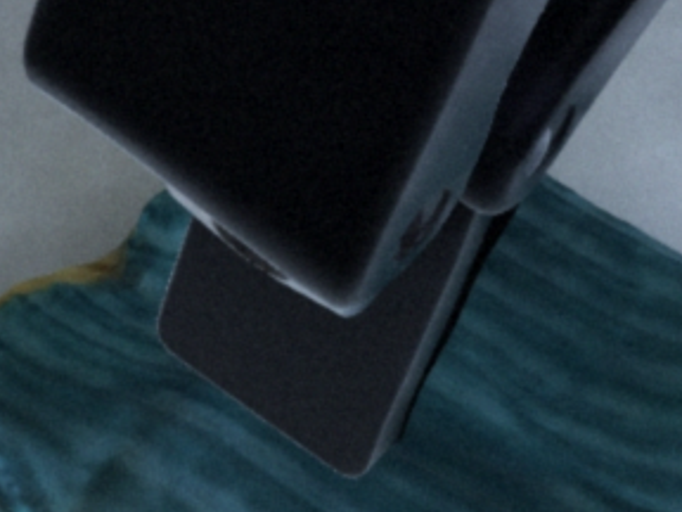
is the point at column 382, row 176 closer than 3 inches to the camera
True or false?

False.

is the point at column 214, row 430 closer than 20 inches to the camera
True or false?

True.

is the point at column 190, row 24 closer than 3.2 inches to the camera
True or false?

False.

